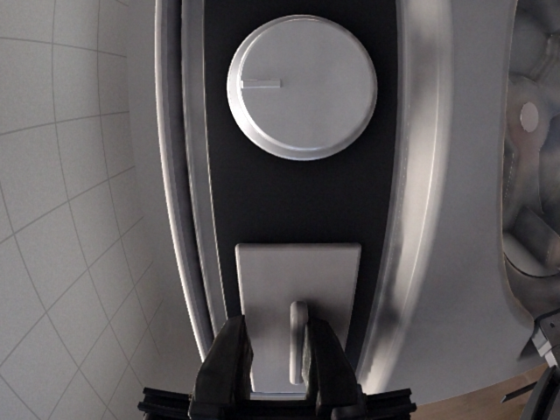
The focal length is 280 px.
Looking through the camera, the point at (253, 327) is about 0.12 metres away.
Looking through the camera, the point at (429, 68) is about 0.08 metres away.
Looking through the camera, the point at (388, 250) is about 0.12 metres away.
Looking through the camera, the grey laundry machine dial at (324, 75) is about 0.07 metres away.
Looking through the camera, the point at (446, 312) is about 0.11 metres away.
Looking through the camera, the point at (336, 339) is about 0.10 metres away.
